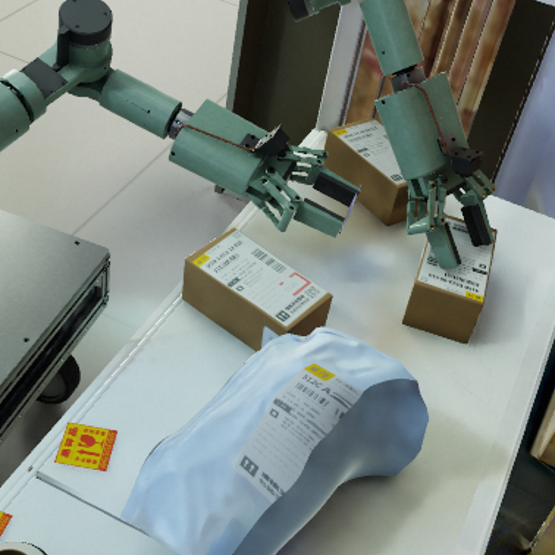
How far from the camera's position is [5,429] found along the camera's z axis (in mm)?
1415

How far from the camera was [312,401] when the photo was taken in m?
0.75

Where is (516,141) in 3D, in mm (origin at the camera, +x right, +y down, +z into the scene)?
(515, -293, 1960)

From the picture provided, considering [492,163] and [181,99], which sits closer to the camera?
[492,163]

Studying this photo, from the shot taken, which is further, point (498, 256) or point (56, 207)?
point (56, 207)

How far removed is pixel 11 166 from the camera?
2351 mm

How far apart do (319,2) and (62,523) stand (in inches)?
23.27

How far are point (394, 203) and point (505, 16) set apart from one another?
70.5 cm

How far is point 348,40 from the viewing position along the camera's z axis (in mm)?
1216

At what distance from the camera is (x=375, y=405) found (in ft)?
2.60

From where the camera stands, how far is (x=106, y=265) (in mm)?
1613

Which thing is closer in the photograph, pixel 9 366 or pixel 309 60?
pixel 9 366

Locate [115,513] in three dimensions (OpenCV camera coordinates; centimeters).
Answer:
(-14.5, 21.0, 78.6)

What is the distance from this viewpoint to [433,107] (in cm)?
98.1

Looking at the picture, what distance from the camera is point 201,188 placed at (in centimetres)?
240.8

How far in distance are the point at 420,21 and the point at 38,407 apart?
108.9cm

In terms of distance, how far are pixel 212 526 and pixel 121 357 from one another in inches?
11.42
